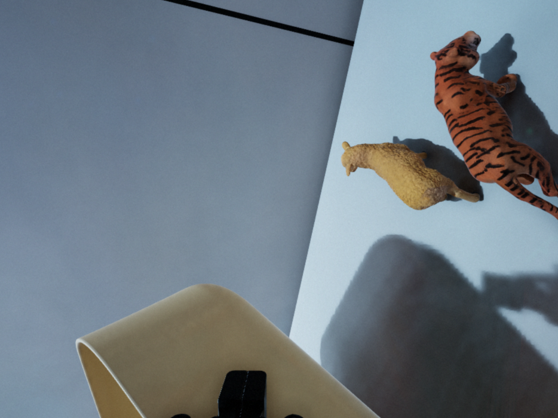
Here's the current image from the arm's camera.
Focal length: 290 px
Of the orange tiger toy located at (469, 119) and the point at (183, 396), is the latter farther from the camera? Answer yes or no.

No.

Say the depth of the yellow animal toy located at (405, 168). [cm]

About 18.8 cm.

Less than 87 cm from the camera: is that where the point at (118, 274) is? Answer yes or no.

Yes.

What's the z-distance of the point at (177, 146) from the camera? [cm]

About 31.4 cm.

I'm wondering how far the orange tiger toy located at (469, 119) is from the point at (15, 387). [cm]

About 56.7 cm.

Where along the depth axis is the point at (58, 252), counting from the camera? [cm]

About 32.1 cm.

